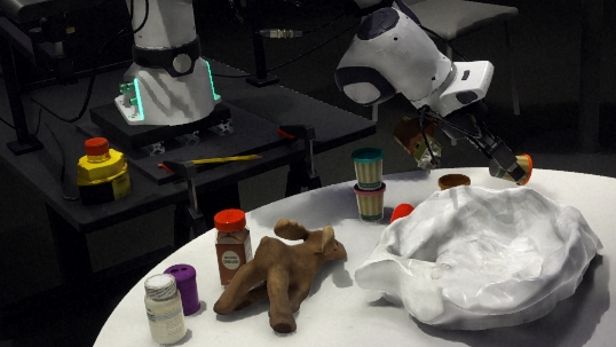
[request] Looking at this photo, what's the depth of the pill bottle at (167,321) (metres)? Tell me briefly.
[reply] About 1.18 m from the camera.
[request] Point (46,293) is less than 4.4 m from camera, true? Write 1 for yes and 0 for no.
[reply] 1
[request] What's the z-distance of the stop button at (96,188) from the camera (metres)? Tell me briefly.
[reply] The depth is 1.50 m.
